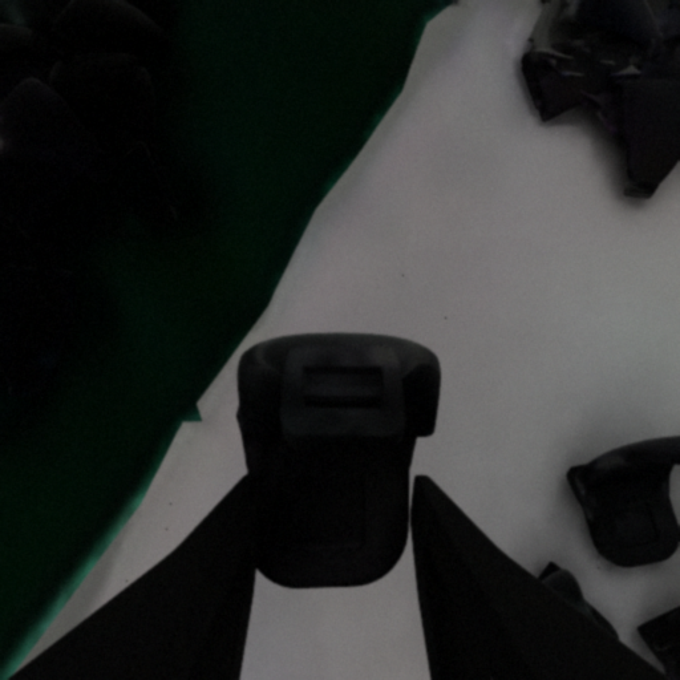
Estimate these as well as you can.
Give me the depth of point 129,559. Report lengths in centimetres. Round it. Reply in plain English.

Point 129,559 lies at roughly 20 centimetres from the camera.

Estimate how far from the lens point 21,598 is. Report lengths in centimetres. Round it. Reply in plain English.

In camera coordinates, point 21,598 has a depth of 20 centimetres.

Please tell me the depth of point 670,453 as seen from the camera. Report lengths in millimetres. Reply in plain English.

The depth of point 670,453 is 158 millimetres.

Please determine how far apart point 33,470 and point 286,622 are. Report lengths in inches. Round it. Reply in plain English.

Straight-line distance, point 33,470 to point 286,622: 5 inches.

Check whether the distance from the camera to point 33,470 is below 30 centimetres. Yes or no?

Yes

